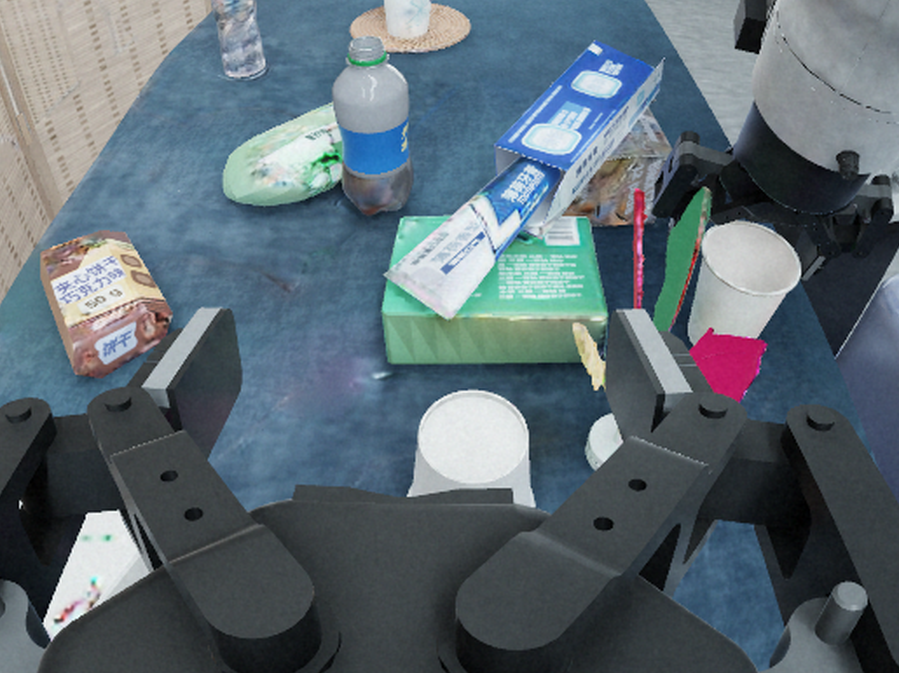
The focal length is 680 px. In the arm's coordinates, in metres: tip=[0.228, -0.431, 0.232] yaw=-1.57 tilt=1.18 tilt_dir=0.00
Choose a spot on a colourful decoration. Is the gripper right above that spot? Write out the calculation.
Colourful decoration: at (681, 264)
Spot straight below the gripper: (437, 623)
Offset right in the picture ≈ 0.127 m
Offset up in the picture ≈ 0.142 m
Picture right, in the arm's axes = (cos(yaw), sin(yaw)) = (cos(-1.57), sin(-1.57)) = (0.001, -1.000)
Picture up, in the arm's axes = (-sin(yaw), cos(yaw)) = (1.000, 0.001)
Move = offset right × picture right + offset up × picture up = 0.127 × (0.001, -1.000) + 0.142 × (1.000, 0.001) = (0.142, -0.127) m
Goal = tip + move = (0.228, -0.431) + (0.142, -0.127) = (0.370, -0.558) m
Length of the move = √(0.142² + (-0.127)²) = 0.191 m
Lined up (within 0.02 m)? 0.191 ≥ 0.02, so no
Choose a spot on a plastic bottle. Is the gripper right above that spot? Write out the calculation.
Plastic bottle: at (376, 108)
Spot straight below the gripper: (437, 623)
Offset right in the picture ≈ -0.050 m
Offset up in the picture ≈ 0.334 m
Picture right, in the arm's axes = (cos(yaw), sin(yaw)) = (cos(-1.57), sin(-1.57)) = (0.001, -1.000)
Picture up, in the arm's axes = (-sin(yaw), cos(yaw)) = (1.000, 0.001)
Move = offset right × picture right + offset up × picture up = -0.050 × (0.001, -1.000) + 0.334 × (1.000, 0.001) = (0.334, 0.050) m
Goal = tip + move = (0.228, -0.431) + (0.334, 0.050) = (0.562, -0.381) m
Length of the move = √(0.334² + 0.050²) = 0.338 m
Lined up (within 0.02 m)? 0.338 ≥ 0.02, so no
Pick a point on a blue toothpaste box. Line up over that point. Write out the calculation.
Blue toothpaste box: at (564, 128)
Spot straight below the gripper: (437, 623)
Offset right in the picture ≈ 0.091 m
Offset up in the picture ≈ 0.322 m
Picture right, in the arm's axes = (cos(yaw), sin(yaw)) = (cos(-1.57), sin(-1.57)) = (0.001, -1.000)
Picture up, in the arm's axes = (-sin(yaw), cos(yaw)) = (1.000, 0.001)
Move = offset right × picture right + offset up × picture up = 0.091 × (0.001, -1.000) + 0.322 × (1.000, 0.001) = (0.322, -0.091) m
Goal = tip + move = (0.228, -0.431) + (0.322, -0.091) = (0.550, -0.522) m
Length of the move = √(0.322² + (-0.091)²) = 0.335 m
Lined up before the move (within 0.02 m)? 0.335 ≥ 0.02, so no
